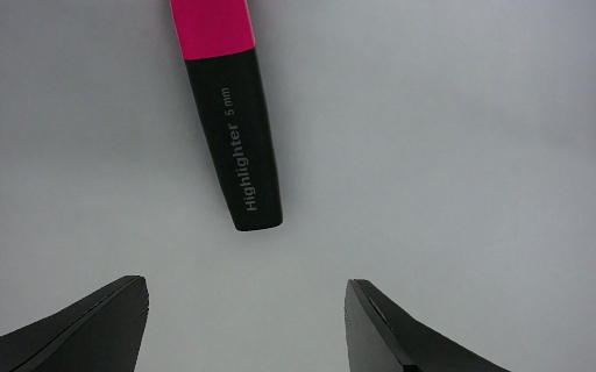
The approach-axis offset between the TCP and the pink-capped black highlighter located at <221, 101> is 6.7 cm.
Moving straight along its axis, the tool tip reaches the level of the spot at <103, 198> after 7.1 cm.
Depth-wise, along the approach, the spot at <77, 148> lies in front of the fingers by 7.7 cm.
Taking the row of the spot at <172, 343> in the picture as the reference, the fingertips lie above it.
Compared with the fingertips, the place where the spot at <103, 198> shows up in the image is higher.
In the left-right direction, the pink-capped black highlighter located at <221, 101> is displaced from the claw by 1.3 cm left.
